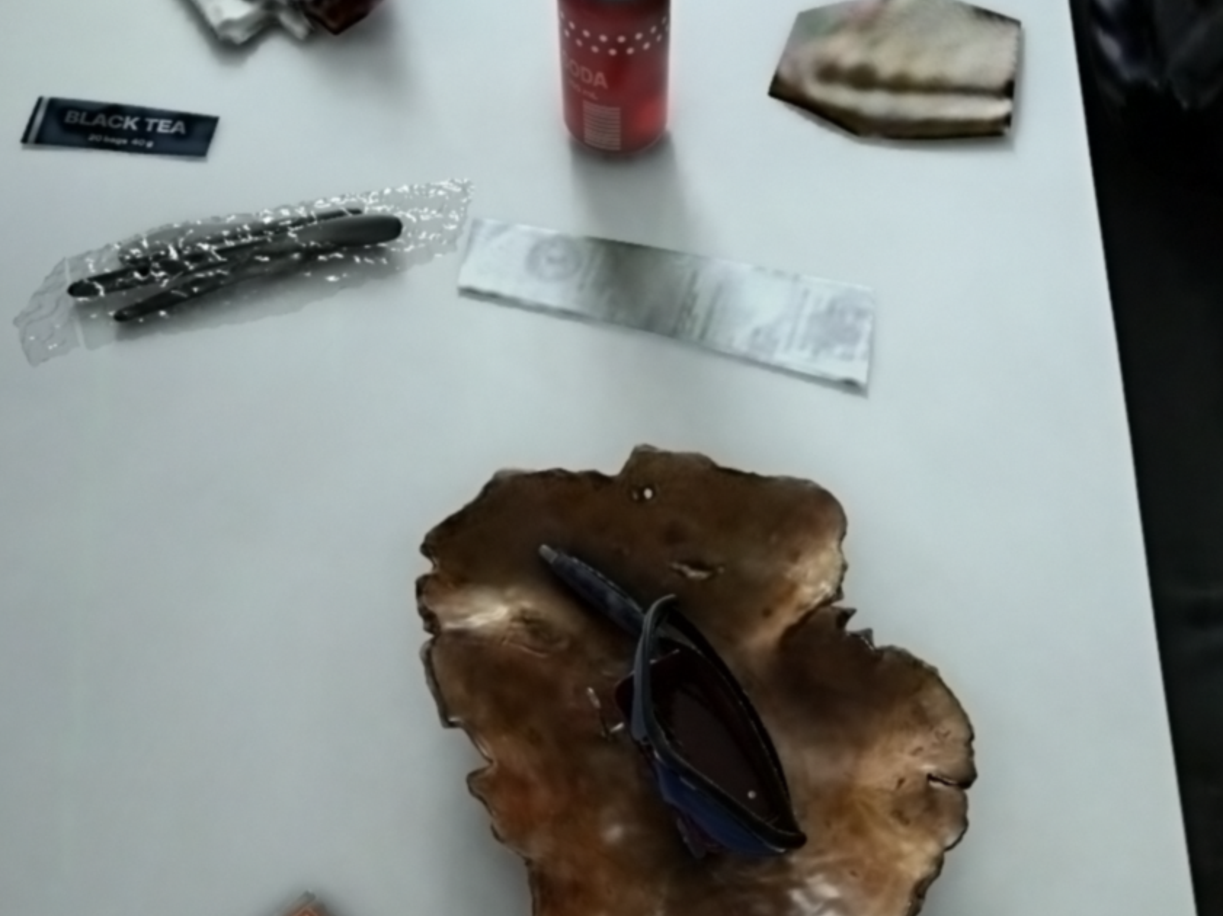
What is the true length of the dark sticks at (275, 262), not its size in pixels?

0.258 m, roughly.

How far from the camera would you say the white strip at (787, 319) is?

Somewhere near 0.938 m.

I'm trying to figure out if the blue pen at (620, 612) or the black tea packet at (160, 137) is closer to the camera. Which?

The closer one is the blue pen.

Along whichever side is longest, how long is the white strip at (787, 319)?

around 0.249 m

